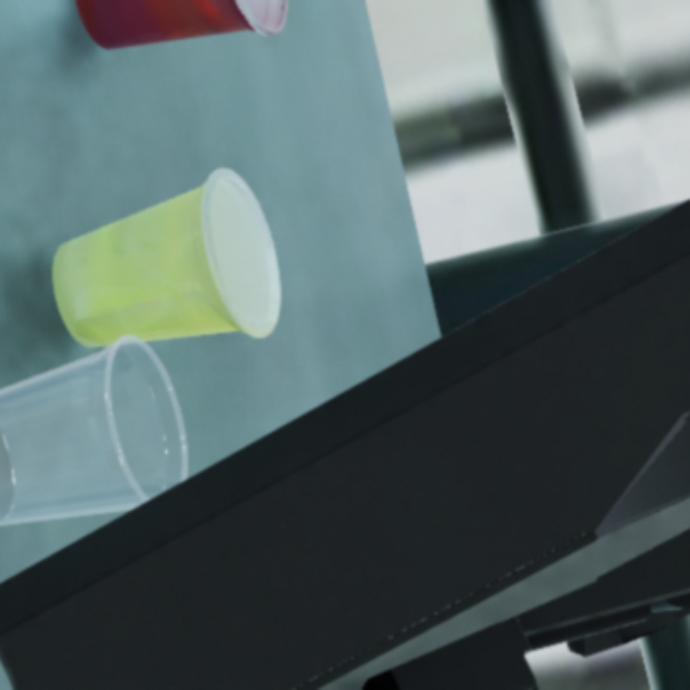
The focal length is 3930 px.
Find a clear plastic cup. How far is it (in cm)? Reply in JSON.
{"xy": [114, 442], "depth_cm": 152.5}
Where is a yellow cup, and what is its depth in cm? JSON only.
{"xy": [126, 282], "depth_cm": 167.0}
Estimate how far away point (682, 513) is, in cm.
123.8
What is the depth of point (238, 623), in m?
1.25
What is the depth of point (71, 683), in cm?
126.8
